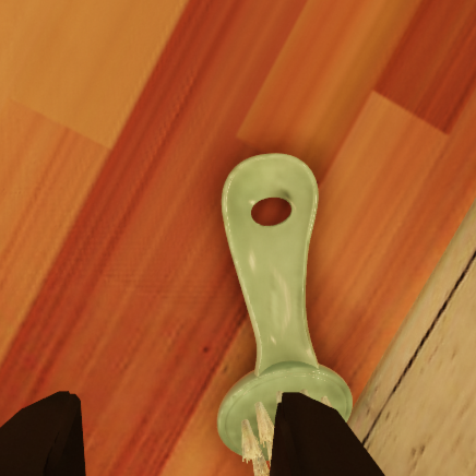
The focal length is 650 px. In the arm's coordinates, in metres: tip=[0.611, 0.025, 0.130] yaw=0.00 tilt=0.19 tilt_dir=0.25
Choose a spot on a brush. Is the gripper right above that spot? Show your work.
Brush: at (274, 284)
Where the gripper would land: (143, 312)
Offset right in the image ≈ 0.037 m
Offset up in the image ≈ 0.008 m
Image right, in the arm's axes = (cos(yaw), sin(yaw)) = (cos(0.00), sin(0.00)) = (1.000, 0.000)
Image up, in the arm's axes = (-sin(yaw), cos(yaw)) = (0.000, 1.000)
Move = offset right × image right + offset up × image up = 0.037 × (1.000, 0.000) + 0.008 × (0.000, 1.000) = (0.037, 0.008) m
Target = tip + move = (0.611, 0.025) + (0.037, 0.008) = (0.648, 0.033) m
Distance to move = √(0.037² + 0.008²) = 0.038 m
Lined up (within 0.02 m)? 0.038 ≥ 0.02, so no
